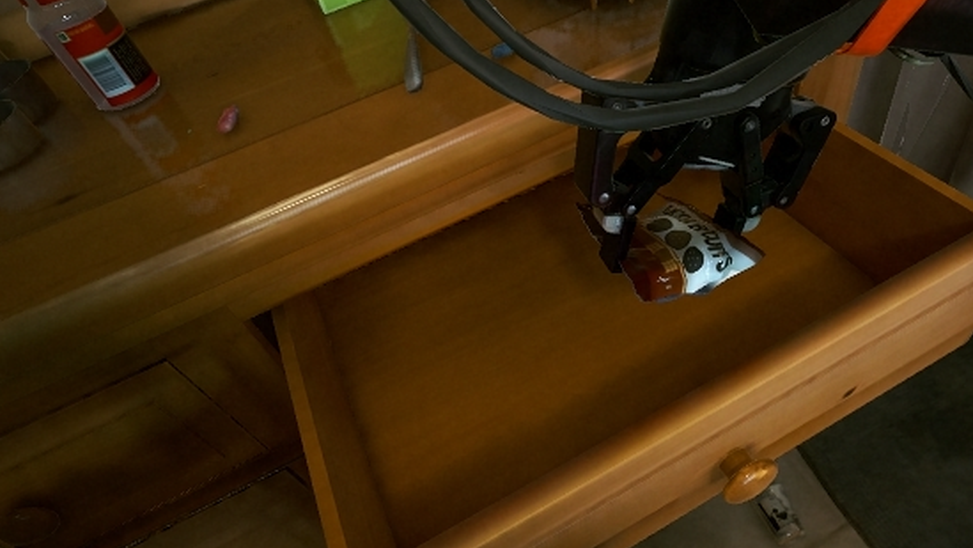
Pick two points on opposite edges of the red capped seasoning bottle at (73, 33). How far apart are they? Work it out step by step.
True size ≈ 5.4 cm
Endpoints: (51, 52), (109, 5)
Apparent size = sqrt((109 - 51)^2 + (52 - 5)^2) = 75 px
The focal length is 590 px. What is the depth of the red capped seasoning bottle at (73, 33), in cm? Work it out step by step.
Depth = focal length * true size / apparent size = 590 * 5.4 / 75 = 42.5 cm
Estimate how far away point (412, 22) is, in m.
0.14
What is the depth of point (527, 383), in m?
0.54
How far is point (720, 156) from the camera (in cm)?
31.7
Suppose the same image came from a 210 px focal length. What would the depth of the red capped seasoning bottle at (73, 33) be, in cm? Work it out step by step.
Depth = focal length * true size / apparent size = 210 * 5.4 / 75 = 15.1 cm
